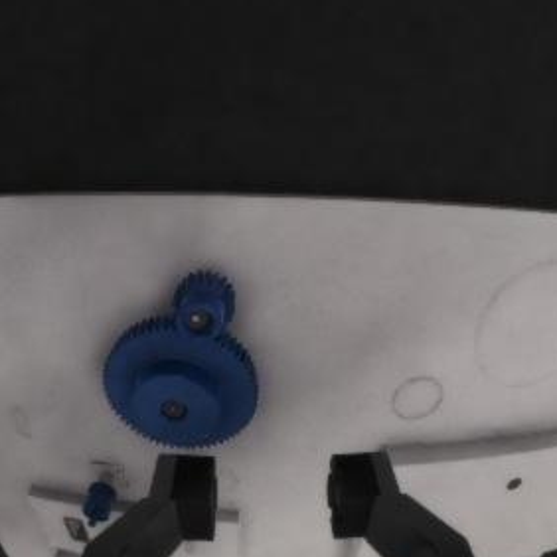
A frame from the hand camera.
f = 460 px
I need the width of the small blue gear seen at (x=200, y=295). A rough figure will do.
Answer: 1 in.
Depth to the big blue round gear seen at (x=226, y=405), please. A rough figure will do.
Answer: 7 in.
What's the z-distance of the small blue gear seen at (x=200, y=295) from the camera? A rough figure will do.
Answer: 6 in.
